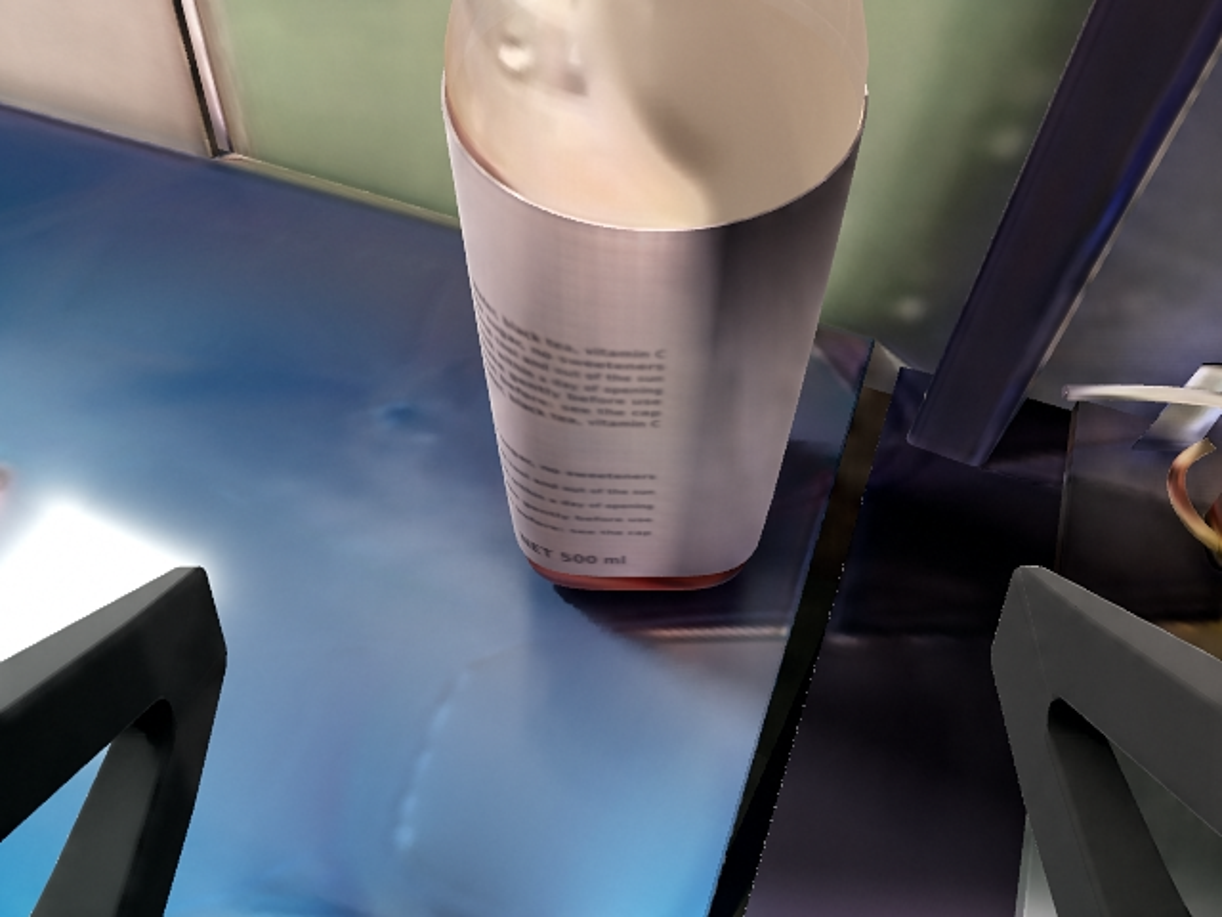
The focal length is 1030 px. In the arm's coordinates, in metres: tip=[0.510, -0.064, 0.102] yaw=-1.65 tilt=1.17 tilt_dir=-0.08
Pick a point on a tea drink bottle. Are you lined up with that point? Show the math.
Tea drink bottle: at (627, 151)
Where the gripper would land if lowered straight down: (608, 858)
Gap right in the image ≈ 0.002 m
Gap up in the image ≈ 0.058 m
Image right, in the arm's axes = (cos(yaw), sin(yaw)) = (cos(-1.65), sin(-1.65)) = (-0.079, -0.997)
Image up, in the arm's axes = (-sin(yaw), cos(yaw)) = (0.997, -0.079)
Move = gap right × image right + gap up × image up = 0.002 × (-0.079, -0.997) + 0.058 × (0.997, -0.079) = (0.058, -0.007) m
Target = tip + move = (0.510, -0.064) + (0.058, -0.007) = (0.568, -0.071) m
Length of the move = √(0.058² + (-0.007)²) = 0.058 m
Lined up (within 0.02 m)? 0.058 ≥ 0.02, so no
